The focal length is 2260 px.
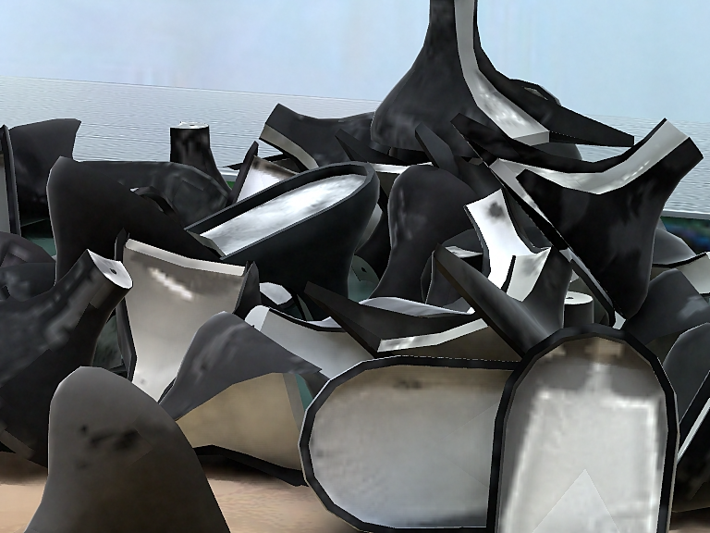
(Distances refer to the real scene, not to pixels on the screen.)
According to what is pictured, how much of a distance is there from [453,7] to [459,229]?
79 millimetres

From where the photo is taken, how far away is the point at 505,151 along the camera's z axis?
66.9 cm

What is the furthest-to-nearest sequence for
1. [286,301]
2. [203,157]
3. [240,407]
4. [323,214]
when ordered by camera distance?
[203,157] → [286,301] → [323,214] → [240,407]

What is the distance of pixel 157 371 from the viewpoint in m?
0.642

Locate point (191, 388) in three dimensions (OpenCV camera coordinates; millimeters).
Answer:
(-44, 33, 607)

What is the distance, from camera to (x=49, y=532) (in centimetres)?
52.2

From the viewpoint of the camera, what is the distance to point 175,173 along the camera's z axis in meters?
0.836

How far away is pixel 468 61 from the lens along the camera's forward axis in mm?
793

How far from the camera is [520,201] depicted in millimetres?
682

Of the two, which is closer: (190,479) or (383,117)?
(190,479)

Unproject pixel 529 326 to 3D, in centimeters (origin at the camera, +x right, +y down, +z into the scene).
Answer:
(4.4, 1.5, 57.0)

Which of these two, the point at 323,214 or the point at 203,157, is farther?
the point at 203,157

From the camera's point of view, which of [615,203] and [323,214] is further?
[323,214]

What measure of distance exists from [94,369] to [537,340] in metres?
0.114

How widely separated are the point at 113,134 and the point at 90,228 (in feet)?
1.224

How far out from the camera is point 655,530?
1.718 feet

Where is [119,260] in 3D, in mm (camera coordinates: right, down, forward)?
(-67, -2, 647)

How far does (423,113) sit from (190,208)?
10.2cm

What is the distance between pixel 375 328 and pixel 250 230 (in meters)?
0.163

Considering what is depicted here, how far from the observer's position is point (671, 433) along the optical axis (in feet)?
1.727

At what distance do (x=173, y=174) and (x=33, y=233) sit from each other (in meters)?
0.097

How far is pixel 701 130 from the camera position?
1037 millimetres

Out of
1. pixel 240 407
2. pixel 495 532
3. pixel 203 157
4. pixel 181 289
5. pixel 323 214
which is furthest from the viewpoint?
pixel 203 157
